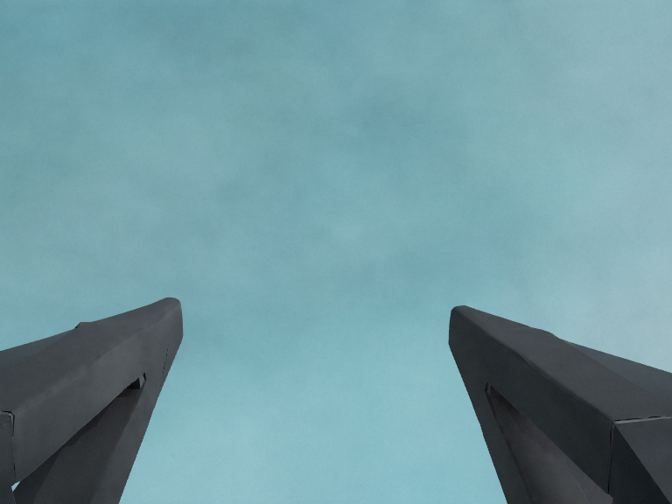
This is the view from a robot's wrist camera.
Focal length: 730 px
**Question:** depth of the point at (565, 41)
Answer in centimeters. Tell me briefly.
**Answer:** It's 30.9 centimetres away.

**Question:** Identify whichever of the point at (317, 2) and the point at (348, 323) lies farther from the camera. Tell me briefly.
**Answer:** That would be the point at (317, 2).

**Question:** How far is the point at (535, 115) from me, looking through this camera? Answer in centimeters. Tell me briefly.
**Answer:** Somewhere near 29.7 centimetres.

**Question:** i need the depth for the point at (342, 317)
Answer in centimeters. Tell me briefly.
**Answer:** It's roughly 26.9 centimetres from the lens.

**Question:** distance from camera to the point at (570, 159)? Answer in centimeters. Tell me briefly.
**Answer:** The depth is 29.0 centimetres.

